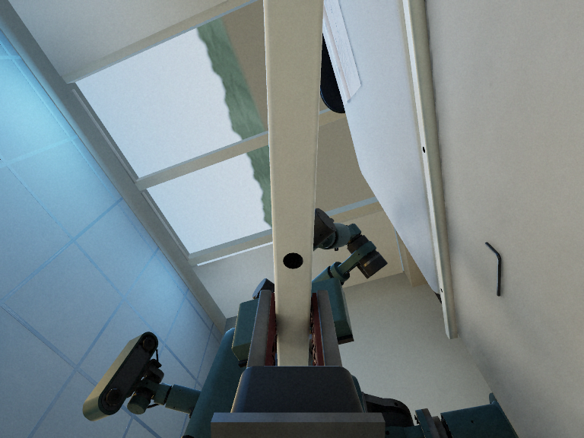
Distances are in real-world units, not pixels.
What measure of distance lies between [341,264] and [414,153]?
1.355 ft

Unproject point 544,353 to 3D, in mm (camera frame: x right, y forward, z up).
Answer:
(225, 259, -120)

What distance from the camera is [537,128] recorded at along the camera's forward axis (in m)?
0.186

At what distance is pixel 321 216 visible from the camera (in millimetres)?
503

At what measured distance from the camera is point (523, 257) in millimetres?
245

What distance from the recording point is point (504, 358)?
0.349 metres

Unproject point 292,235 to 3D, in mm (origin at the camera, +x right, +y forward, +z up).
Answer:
(0, 107, -6)

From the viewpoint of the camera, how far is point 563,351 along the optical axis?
0.755 ft

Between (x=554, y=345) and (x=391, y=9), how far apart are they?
1.317ft

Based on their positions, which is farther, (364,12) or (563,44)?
(364,12)

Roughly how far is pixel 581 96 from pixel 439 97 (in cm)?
17.2

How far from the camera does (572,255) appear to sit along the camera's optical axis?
0.189 meters

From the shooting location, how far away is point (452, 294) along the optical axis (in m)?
0.467

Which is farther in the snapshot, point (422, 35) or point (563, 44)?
point (422, 35)

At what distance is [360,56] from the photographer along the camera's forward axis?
0.606 metres

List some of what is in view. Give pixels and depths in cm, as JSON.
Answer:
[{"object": "white instruction booklet", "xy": [337, 34], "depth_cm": 76.7}, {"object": "white bar", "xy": [294, 39], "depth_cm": 7.7}]

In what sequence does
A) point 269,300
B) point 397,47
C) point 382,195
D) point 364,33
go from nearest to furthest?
point 269,300, point 397,47, point 364,33, point 382,195

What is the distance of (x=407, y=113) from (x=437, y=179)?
12.2 centimetres
